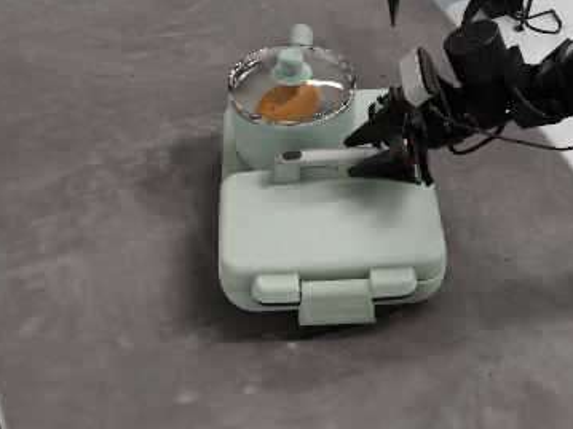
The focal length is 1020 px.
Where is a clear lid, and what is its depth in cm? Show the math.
Location: (260, 86)
Edges: (228, 83), (355, 83)
Apparent span = 355 − 228 = 127 px
True span ≈ 15.5 cm
Depth = focal length × true span / apparent span = 1020 × 15.5 / 127 = 124.5 cm
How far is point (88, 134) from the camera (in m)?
1.410
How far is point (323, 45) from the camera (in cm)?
153.9
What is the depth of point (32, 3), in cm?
162.5
